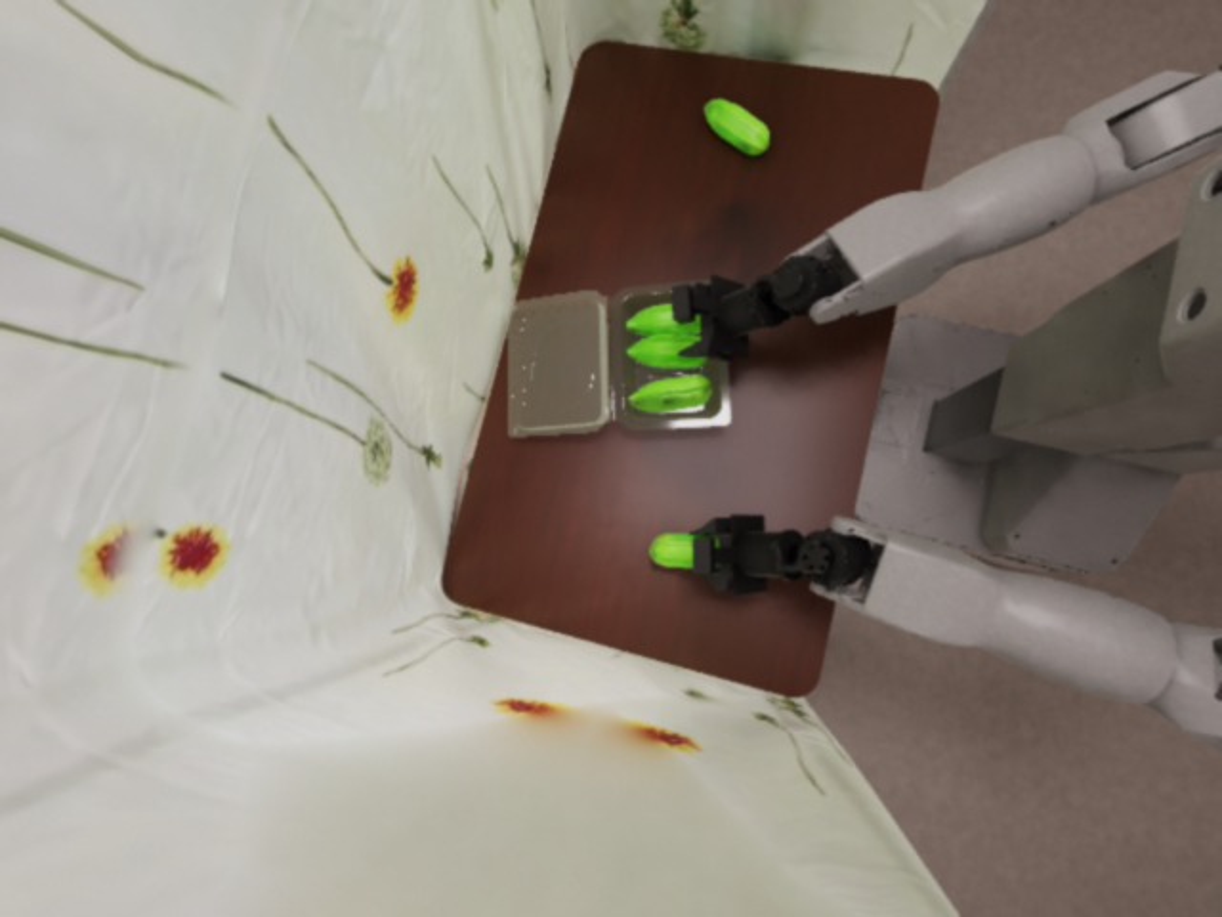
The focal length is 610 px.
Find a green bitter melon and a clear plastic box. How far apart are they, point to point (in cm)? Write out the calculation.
Green bitter melon: at (655, 394), depth ≈ 92.7 cm
Clear plastic box: at (569, 346), depth ≈ 98.1 cm
Offset across the image ≈ 15.8 cm
Depth offset = 98.1 − 92.7 = 5.4 cm
Total distance = √(offset across the image² + depth offset²) = √(15.8² + 5.4²) = 16.7 cm
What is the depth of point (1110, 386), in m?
0.733
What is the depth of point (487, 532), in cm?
98.2
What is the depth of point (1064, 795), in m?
1.481
